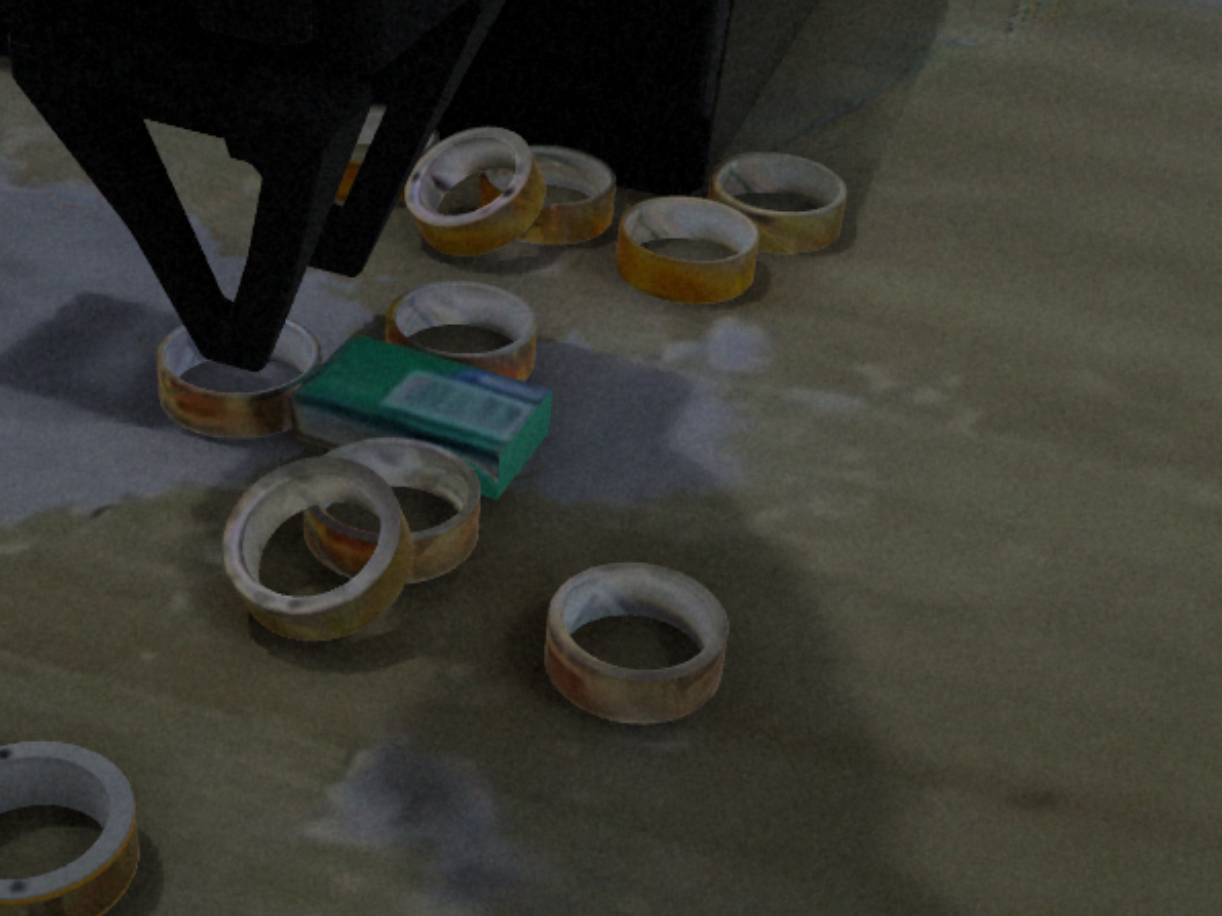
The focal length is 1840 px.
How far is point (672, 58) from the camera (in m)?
0.496
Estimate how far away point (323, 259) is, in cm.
42.7
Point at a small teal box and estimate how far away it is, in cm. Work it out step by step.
Pixel: (411, 395)
Edges: (306, 378), (535, 448)
Size in the image = √((535 − 306)² + (448 − 378)²) = 239 px
True size ≈ 5.3 cm
Depth = focal length × true size / size in the image = 1840 × 5.3 / 239 = 40.8 cm
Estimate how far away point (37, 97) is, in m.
0.349
